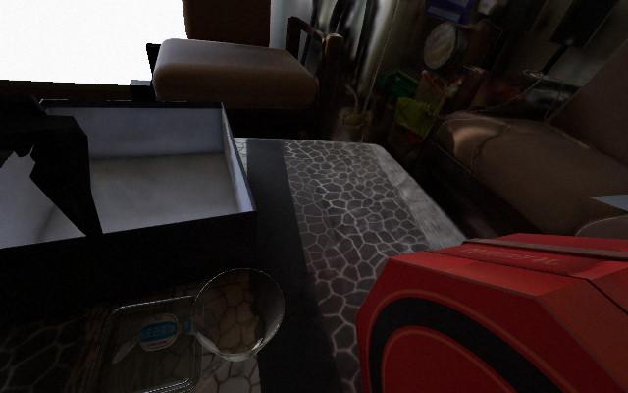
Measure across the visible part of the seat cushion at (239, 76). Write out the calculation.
True size ≈ 56.9 cm
Endpoints: (155, 67), (318, 85)
Apparent size = √((318 - 155)² + (85 - 67)²) = 164 px
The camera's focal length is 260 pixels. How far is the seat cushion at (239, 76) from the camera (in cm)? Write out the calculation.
Distance = focal length × true size / apparent size = 260 × 56.9 / 164 = 90.2 cm
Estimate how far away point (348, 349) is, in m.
0.324
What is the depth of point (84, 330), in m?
0.292
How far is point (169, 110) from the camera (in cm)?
50.3
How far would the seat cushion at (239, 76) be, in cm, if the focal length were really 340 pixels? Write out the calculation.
Distance = focal length × true size / apparent size = 340 × 56.9 / 164 = 118.0 cm
